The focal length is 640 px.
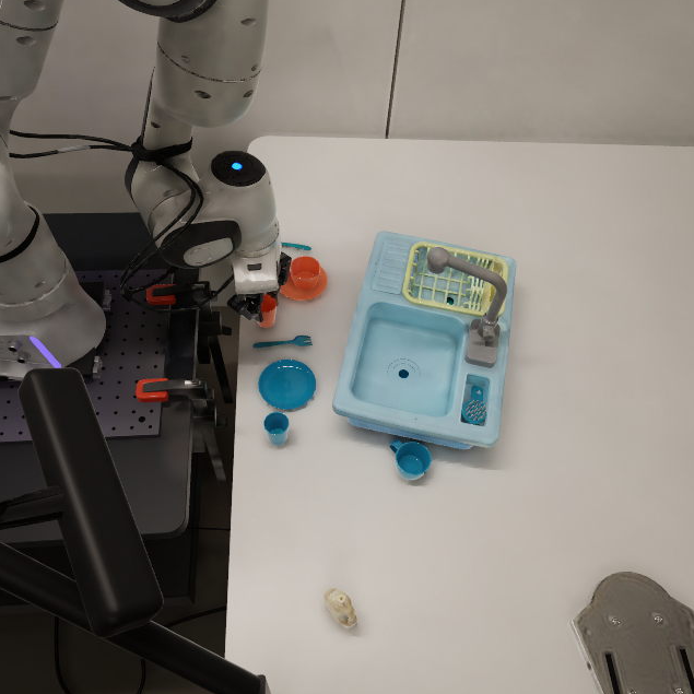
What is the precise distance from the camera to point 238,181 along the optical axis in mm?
832

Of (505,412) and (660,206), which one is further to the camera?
(660,206)

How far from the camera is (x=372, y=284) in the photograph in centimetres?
111.9

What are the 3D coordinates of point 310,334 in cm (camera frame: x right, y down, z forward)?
(-6.6, -2.1, 117.7)

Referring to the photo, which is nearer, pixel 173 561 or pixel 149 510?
pixel 149 510

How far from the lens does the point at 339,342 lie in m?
1.171

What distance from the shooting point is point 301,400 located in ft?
3.594

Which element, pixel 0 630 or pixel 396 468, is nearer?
pixel 396 468

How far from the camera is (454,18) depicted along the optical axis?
1253mm

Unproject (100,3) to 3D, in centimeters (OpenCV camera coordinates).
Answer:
(-45.3, -62.9, 120.8)

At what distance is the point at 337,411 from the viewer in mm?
995

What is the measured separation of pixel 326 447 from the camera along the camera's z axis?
1055mm

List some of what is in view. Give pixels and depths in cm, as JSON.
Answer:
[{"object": "blue mug", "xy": [410, 459], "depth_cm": 104.8}, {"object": "yellow dish rack", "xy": [486, 292], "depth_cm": 114.1}, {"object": "light blue toy sink", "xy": [389, 376], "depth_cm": 109.3}, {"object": "grey metal mounting plate", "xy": [659, 669], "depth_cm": 87.3}, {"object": "blue plate", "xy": [281, 383], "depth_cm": 111.3}]

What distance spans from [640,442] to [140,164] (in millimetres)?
920

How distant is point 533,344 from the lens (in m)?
1.193

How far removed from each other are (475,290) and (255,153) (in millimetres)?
604

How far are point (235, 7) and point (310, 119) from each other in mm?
839

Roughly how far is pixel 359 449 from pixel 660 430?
1.770 ft
